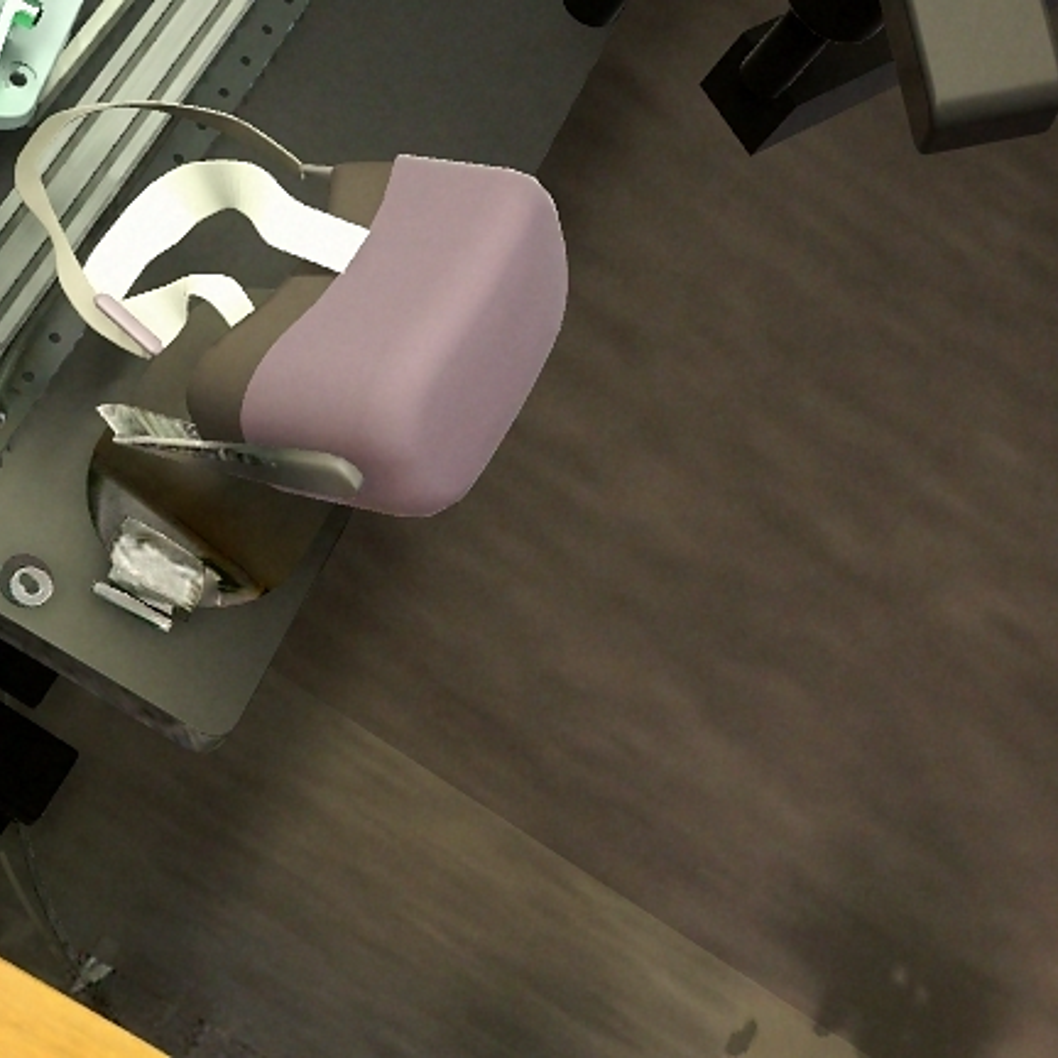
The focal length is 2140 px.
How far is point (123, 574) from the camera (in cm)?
98.4
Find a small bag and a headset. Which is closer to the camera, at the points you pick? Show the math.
Small bag: at (138, 564), depth ≈ 98.6 cm
Headset: at (412, 397), depth ≈ 84.2 cm
Depths: 84.2 < 98.6
Closer: headset
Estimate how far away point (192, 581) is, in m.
0.994
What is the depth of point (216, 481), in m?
1.027
